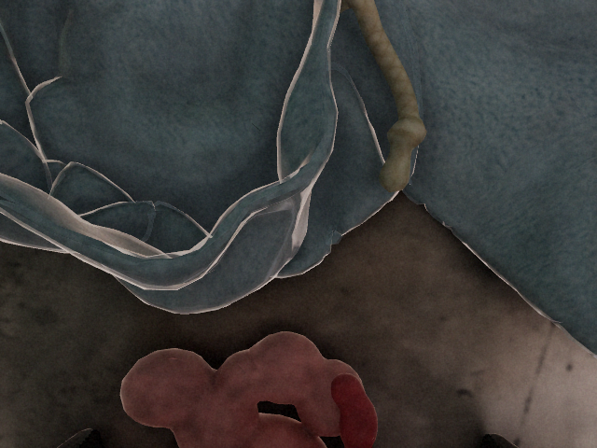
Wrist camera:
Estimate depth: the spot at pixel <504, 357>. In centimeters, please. 9.4
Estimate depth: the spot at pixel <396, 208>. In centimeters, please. 9.1
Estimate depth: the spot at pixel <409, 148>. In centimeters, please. 7.5
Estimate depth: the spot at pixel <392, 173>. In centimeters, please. 7.2
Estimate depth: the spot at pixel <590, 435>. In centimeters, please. 9.6
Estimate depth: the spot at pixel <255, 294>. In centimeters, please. 9.2
